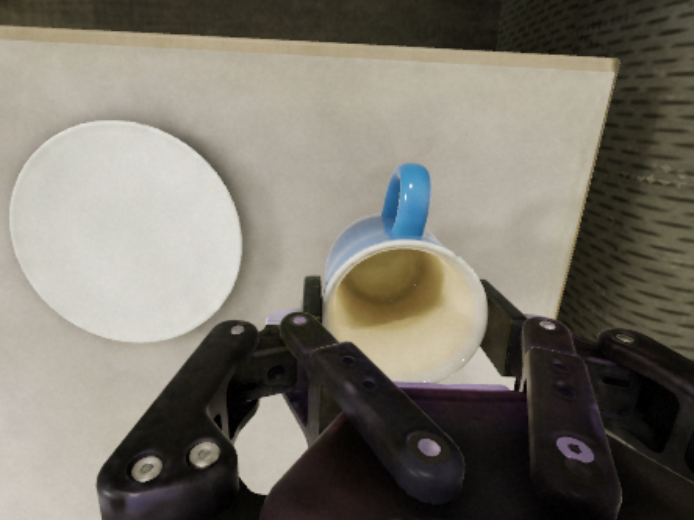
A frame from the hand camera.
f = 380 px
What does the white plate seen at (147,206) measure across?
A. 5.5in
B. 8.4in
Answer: A
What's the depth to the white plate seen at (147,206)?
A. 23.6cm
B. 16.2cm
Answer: A
